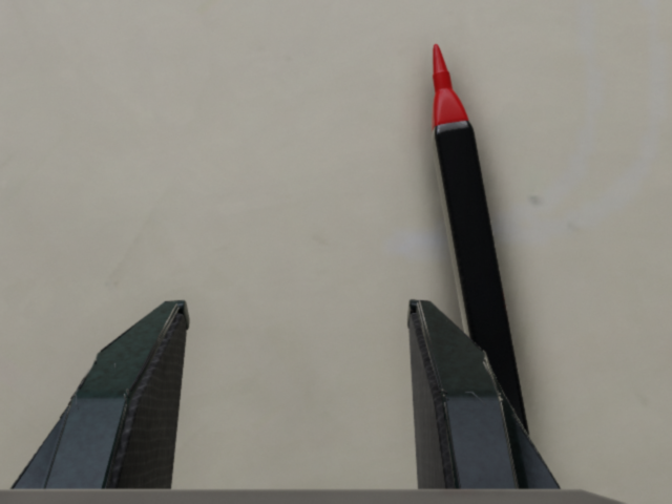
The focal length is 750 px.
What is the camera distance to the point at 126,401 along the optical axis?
0.311 ft

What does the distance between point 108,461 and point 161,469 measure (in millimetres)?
21

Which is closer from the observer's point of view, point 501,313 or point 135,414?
point 135,414

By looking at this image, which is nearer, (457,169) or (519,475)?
(519,475)

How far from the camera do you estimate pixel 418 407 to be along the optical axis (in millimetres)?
113

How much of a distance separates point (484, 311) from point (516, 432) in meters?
0.08

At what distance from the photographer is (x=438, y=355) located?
0.346ft

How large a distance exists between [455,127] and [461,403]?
0.10 metres

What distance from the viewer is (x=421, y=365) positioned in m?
0.11

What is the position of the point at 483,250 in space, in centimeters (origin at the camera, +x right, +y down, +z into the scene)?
(3.5, 0.0, 17.7)

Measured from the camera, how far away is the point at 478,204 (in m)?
0.18

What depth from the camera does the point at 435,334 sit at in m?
0.11

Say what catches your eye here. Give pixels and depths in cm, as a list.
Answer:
- black marker [466, 209]: 17.8 cm

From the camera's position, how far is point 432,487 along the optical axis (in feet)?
0.33

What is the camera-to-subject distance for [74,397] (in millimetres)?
95

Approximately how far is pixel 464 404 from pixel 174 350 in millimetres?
47

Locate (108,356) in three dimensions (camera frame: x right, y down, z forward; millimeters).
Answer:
(-32, 15, 105)

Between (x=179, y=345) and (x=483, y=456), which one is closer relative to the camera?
(x=483, y=456)
